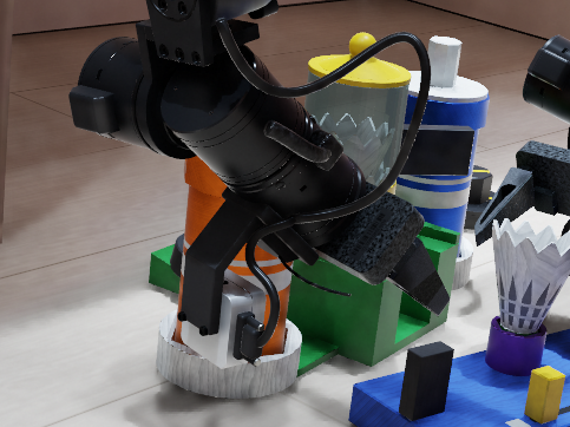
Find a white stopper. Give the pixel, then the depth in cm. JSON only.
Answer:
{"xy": [441, 74], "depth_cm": 112.6}

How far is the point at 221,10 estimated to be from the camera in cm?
69.3

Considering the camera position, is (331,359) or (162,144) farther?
(331,359)

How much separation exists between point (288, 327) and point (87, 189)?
1.184 ft

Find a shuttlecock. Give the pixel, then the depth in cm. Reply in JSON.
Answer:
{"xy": [544, 260], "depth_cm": 92.8}

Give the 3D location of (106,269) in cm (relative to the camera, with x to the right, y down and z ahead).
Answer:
(-13.7, 4.3, 113.3)

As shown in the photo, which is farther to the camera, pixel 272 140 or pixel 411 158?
pixel 411 158

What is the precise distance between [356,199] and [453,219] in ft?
1.25

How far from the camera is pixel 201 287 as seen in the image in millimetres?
766

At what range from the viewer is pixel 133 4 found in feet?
6.33

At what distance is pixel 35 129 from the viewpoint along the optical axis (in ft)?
4.76

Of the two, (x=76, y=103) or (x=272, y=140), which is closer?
(x=272, y=140)

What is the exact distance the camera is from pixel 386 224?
771 millimetres

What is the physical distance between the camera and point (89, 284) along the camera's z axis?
3.613 ft

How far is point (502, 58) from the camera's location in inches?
78.55

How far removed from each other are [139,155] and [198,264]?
656 mm

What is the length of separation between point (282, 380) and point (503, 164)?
2.041ft

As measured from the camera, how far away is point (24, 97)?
5.087ft

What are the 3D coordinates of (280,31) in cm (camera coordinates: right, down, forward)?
(-0.6, -25.0, 199.2)
